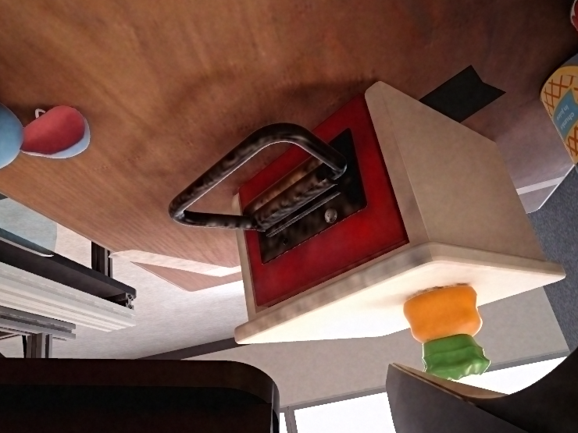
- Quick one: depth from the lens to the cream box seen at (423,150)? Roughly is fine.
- Approximately 9 inches
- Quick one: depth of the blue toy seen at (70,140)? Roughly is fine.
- Approximately 8 inches
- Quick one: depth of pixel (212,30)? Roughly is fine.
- Approximately 7 inches
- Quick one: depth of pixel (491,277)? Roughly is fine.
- Approximately 9 inches
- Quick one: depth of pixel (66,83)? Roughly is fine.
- Approximately 8 inches
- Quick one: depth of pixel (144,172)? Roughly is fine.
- Approximately 11 inches
